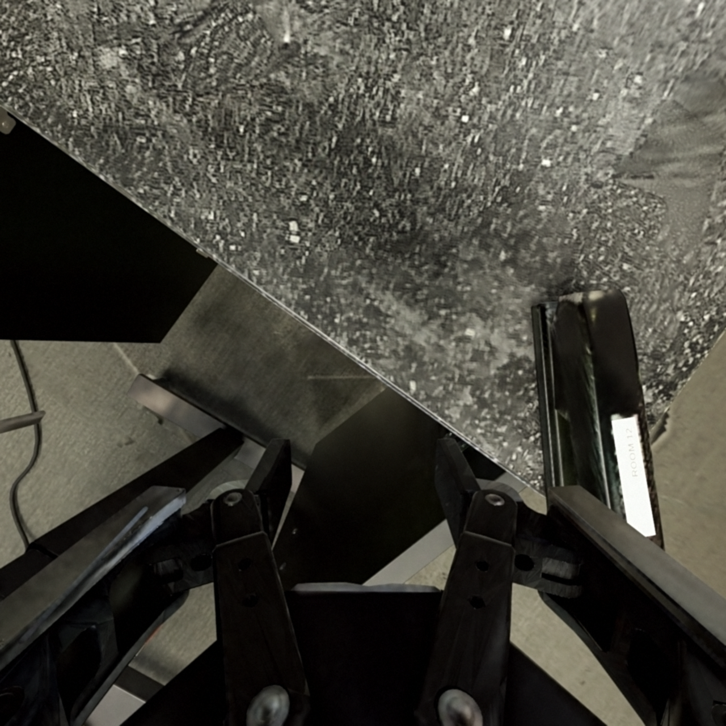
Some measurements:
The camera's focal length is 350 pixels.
Operator: How far would the fingers have to move in a straight line to touch the spot at (582, 26)?
1. 0.129 m
2. 0.281 m
Robot: 2
Operator: Left/right offset of the spot at (639, 190) with respect to the end effector?
1. left: 0.170 m
2. right: 0.170 m
Robot: 2
Operator: Horizontal alignment with the spot at (137, 698) requires moving which way, left or right?
1. right
2. left
Robot: 2
Operator: To aim at the spot at (137, 698), must I shift up or down in what my camera sees?
1. down
2. up
Robot: 1
Operator: i need the depth for the spot at (137, 698)
1. 0.134 m
2. 0.258 m
Robot: 2
